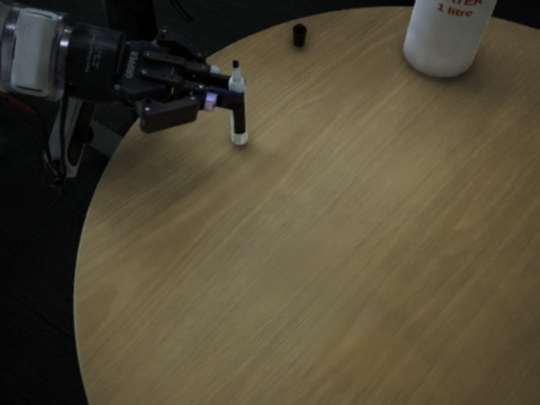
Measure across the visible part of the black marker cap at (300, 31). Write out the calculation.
Real size ~ 3.0 cm
Edges: (300, 23), (300, 46)
Apparent size = 46 - 23 = 23 px
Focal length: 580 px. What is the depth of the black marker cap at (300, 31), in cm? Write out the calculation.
Distance = focal length * real size / apparent size = 580 * 3.0 / 23 = 75.7 cm
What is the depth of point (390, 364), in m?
0.528
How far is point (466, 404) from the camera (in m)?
0.509
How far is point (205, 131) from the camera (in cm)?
68.1
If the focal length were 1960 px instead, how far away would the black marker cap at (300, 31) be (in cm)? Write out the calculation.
Distance = focal length * real size / apparent size = 1960 * 3.0 / 23 = 255.7 cm
